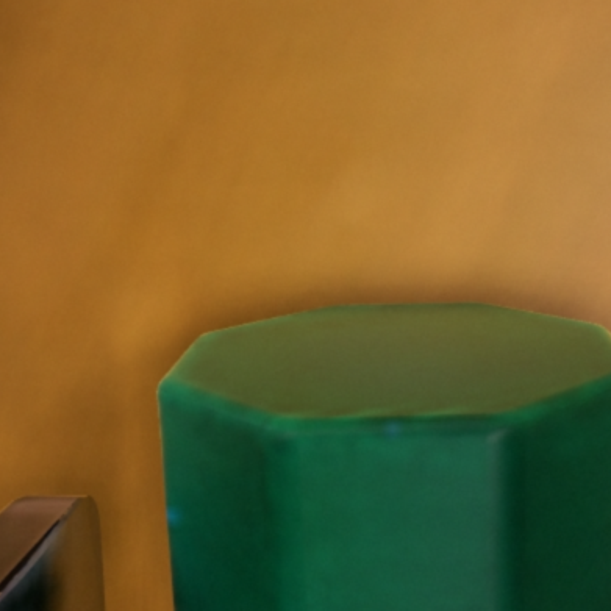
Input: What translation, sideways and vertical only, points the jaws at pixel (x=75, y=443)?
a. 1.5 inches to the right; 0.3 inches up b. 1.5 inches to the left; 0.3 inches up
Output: b. 1.5 inches to the left; 0.3 inches up
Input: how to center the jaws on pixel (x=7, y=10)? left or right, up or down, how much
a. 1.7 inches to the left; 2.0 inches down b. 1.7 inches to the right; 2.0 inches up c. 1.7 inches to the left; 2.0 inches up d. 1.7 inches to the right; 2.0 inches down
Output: c. 1.7 inches to the left; 2.0 inches up
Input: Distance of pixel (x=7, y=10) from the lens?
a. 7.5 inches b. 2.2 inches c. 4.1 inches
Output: c. 4.1 inches
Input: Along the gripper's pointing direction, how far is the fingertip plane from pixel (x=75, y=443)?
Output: 0.5 inches
